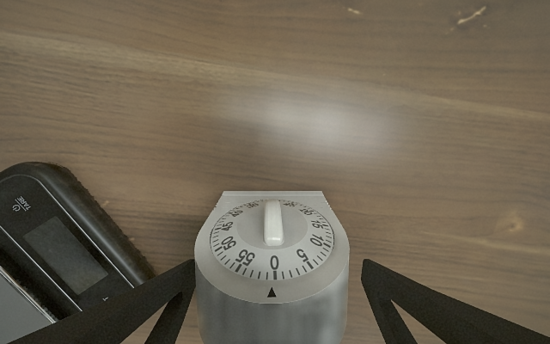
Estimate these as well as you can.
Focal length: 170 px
1. Which lies at the greater depth: pixel (293, 251) or pixel (411, 111)? Reply in plain English.
The more distant is pixel (411, 111).
2. Between the white timer at (261, 260) and pixel (82, 318), which is at greater depth? Reply in plain English.
The white timer at (261, 260) is the farther one.
3. Can you tell how far pixel (339, 288) is from the camera in millimeters? Reply in plain English.
Approximately 68 mm.
4. Range to pixel (483, 211) in millimeters? Reply in plain English.
Maybe 145 mm.
5. Along the viewing direction, how far away is pixel (446, 138) in millimeters? Reply in plain English.
About 135 mm from the camera.
6. Could you work out the distance between pixel (446, 138) and the white timer at (261, 260) in millimeters? Reply in plain English.
164 mm or so.
